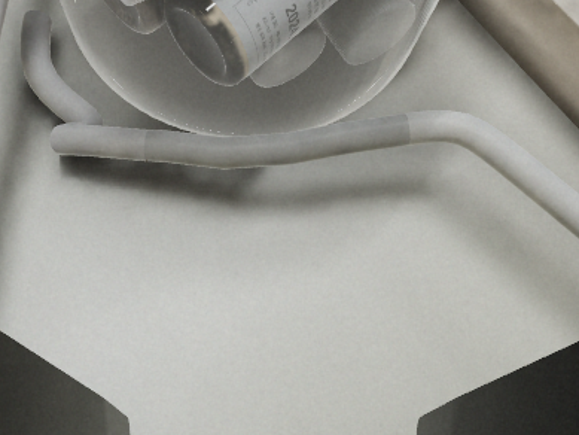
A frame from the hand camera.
Query: 0.08 metres — is the clear container near <289, 24> closer than that to the camera?
Result: No.
Query: i need the depth for the surface at <325, 179>
Result: Along the camera's viewing axis, the surface at <325, 179> is 0.190 metres out.
Query: Tell me how far into the scene the surface at <26, 124> sits, measured from the camera.
Result: The surface at <26, 124> appears at a camera distance of 0.187 metres.
Query: The surface at <340, 169> is how far from the clear container near <289, 24>?
Result: The distance of the clear container near <289, 24> from the surface at <340, 169> is about 0.059 metres.
